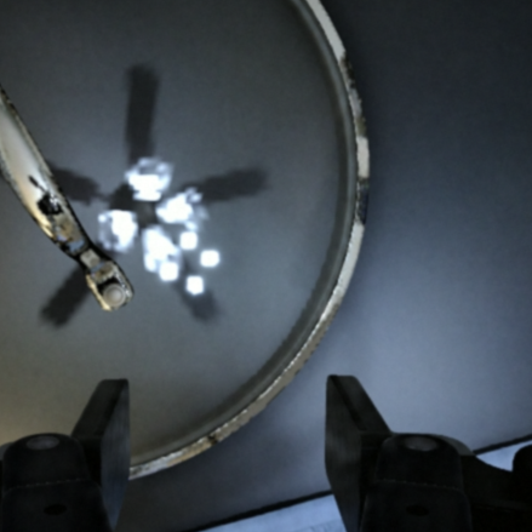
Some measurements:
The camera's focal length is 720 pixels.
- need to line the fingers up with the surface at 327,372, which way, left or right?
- Right!
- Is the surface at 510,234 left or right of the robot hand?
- Pretty sure it's right.
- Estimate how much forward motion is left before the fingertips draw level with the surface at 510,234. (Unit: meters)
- The surface at 510,234 is 0.152 meters ahead.
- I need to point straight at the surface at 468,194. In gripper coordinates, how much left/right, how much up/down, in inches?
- The in-plane displacement from the gripper axis to the surface at 468,194 amounts to 4.1 inches to the right and 1.7 inches up.
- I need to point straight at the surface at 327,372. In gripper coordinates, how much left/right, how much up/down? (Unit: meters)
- Move 0.044 meters to the right and 0.032 meters down.
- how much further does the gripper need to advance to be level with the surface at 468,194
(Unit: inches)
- I'd say 6.1 inches.
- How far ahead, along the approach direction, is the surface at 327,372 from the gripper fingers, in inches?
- Still 5.6 inches.
